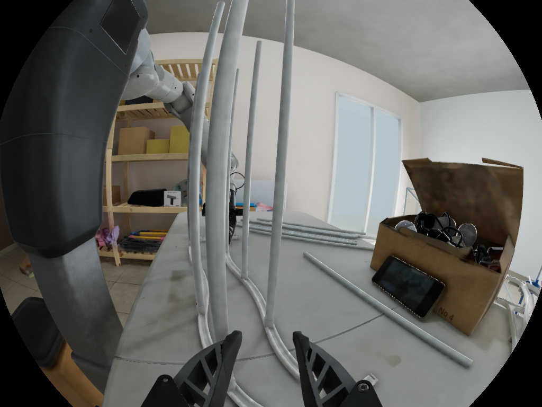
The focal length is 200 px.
1. the pole @ column 221, row 113 further from lens than the black smartphone @ column 405, row 276
Answer yes or no.
No
2. Quick check: how far is the white side support @ column 271, row 333 from the pole @ column 221, row 113?
Just about 27.8 cm.
3. Let me know the depth of the white side support @ column 271, row 333.
Maybe 24.0 cm.
4. Can you measure the black smartphone @ column 405, row 276 to the surface at column 143, row 299?
Approximately 51.5 cm.
5. Compared with the surface at column 465, row 296, is the surface at column 163, row 287 farther from the camera? Answer yes or no.
Yes
